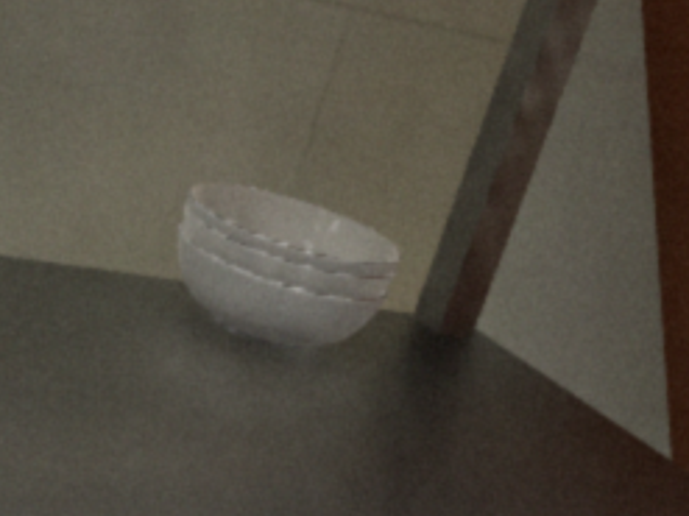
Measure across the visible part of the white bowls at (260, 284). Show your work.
Physical size ≈ 13.4 cm
Edge pixels: (178, 257), (367, 321)
Size in pixels = √((367 − 178)² + (321 − 257)²) = 200 px
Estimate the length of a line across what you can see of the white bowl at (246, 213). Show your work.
Physical size ≈ 15.3 cm
Edge pixels: (190, 195), (398, 264)
Size in pixels = √((398 − 190)² + (264 − 195)²) = 219 px
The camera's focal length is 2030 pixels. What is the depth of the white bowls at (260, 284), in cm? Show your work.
Depth = focal length × physical size ÷ size in pixels = 2030 × 13.4 ÷ 200 = 136.0 cm
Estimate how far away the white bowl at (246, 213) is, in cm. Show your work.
Depth = focal length × physical size ÷ size in pixels = 2030 × 15.3 ÷ 219 = 141.8 cm
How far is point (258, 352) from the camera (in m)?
1.364
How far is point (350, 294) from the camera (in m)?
1.345
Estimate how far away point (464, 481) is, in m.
1.235
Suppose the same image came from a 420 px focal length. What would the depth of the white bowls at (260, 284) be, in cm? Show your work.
Depth = focal length × physical size ÷ size in pixels = 420 × 13.4 ÷ 200 = 28.1 cm
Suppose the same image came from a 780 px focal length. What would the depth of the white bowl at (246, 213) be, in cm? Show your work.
Depth = focal length × physical size ÷ size in pixels = 780 × 15.3 ÷ 219 = 54.5 cm
